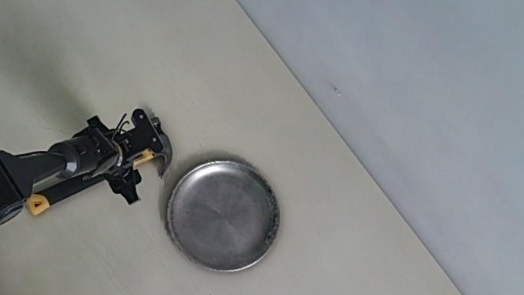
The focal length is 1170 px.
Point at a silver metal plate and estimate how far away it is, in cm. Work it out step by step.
Location: (206, 201)
Endpoints: (167, 216), (279, 216)
Span in the image = 279 − 167 = 112 px
Physical span ≈ 20.3 cm
Depth = focal length × physical span / span in the image = 1170 × 20.3 / 112 = 212.1 cm
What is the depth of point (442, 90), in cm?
169.2
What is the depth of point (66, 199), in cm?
208.4
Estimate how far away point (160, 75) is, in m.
2.14
